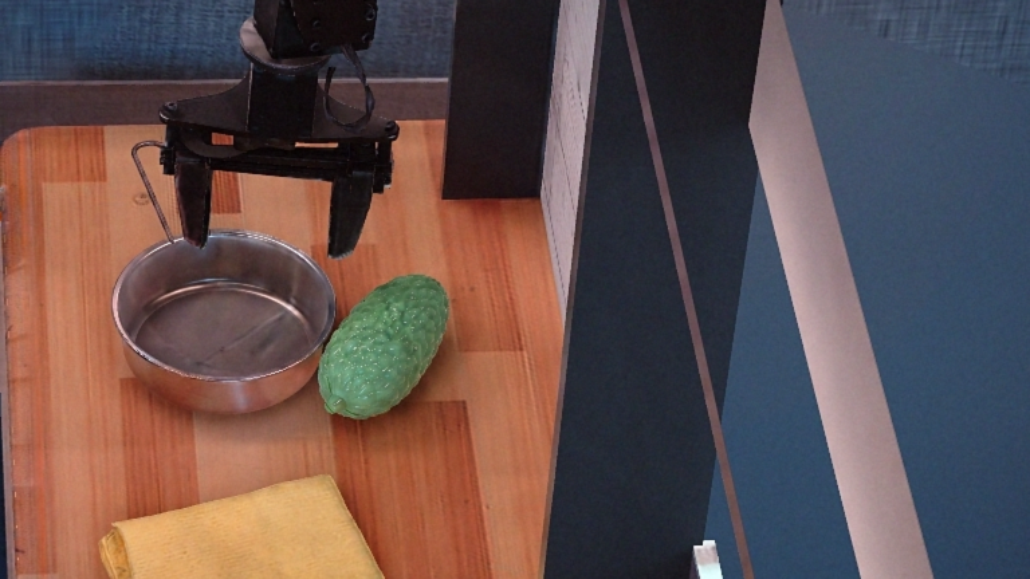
### Estimate the camera's range to the green bumpy vegetable. Answer in feet.
~5.5 ft

### Is the green bumpy vegetable's width under 0.08 ft? Reply YES or NO.
NO

